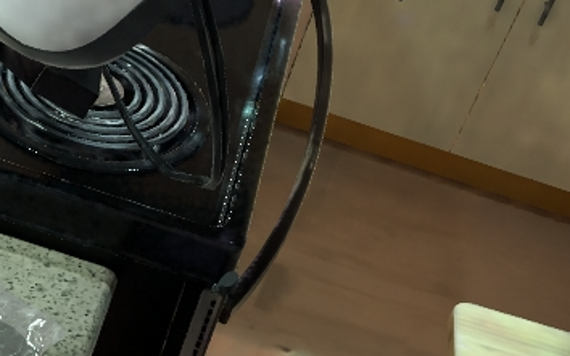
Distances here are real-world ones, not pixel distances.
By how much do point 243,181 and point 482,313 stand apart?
0.307 m

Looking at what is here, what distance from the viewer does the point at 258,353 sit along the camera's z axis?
2.294 meters

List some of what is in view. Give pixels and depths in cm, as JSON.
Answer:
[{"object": "black oven", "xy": [182, 347], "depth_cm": 111.0}, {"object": "door", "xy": [538, 16], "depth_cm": 260.8}]

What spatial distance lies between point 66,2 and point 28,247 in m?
0.537

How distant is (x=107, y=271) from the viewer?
3.472 ft

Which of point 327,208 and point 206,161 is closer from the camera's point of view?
point 206,161

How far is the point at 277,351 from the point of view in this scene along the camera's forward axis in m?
2.314

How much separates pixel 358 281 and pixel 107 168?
1.525 metres

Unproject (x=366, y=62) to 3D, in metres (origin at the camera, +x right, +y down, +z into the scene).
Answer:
(0.179, -0.256, 2.715)

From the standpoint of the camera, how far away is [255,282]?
1130 mm

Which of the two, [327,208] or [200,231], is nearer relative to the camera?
[200,231]

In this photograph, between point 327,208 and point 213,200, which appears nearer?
point 213,200

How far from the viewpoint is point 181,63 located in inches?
49.56

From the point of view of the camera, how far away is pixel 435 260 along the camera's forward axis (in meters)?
2.693

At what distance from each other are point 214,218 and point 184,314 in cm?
9.4

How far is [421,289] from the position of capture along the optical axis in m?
2.598

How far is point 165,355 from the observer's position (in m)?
1.126

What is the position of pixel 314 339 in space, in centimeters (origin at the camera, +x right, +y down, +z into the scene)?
(5.8, 31.3, 237.4)
